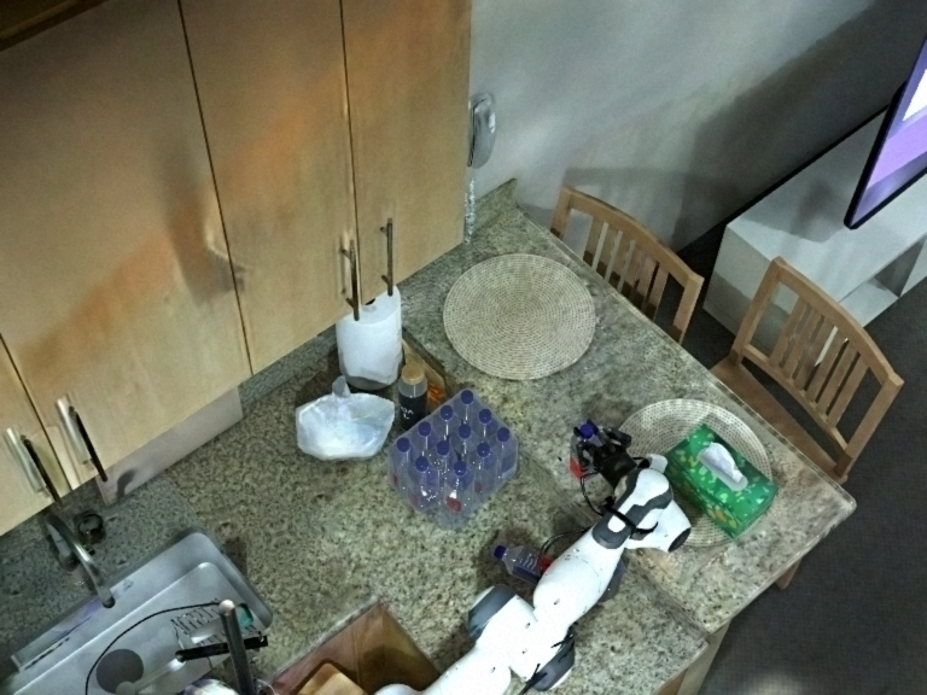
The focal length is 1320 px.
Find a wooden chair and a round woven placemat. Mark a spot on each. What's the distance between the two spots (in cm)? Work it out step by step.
Wooden chair: pixel (805, 443), depth ≈ 348.0 cm
Round woven placemat: pixel (524, 304), depth ≈ 333.7 cm
Offset across the image ≈ 83.1 cm
Depth offset = 348.0 − 333.7 = 14.3 cm
Distance = √(offset across the image² + depth offset²) = √(83.1² + 14.3²) = 84.3 cm
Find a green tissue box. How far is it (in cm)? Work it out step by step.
Pixel: (703, 478)
Edges: (679, 444), (759, 516)
Size in the image = √((759 − 679)² + (516 − 444)²) = 108 px
Physical size ≈ 23.9 cm
Distance from the camera = focal length × physical size / size in the image = 1320 × 23.9 / 108 = 292.1 cm
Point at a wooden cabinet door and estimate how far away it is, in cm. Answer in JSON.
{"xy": [299, 245], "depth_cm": 244.6}
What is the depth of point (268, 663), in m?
2.90
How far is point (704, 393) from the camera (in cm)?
319.8
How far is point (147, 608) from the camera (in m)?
3.20
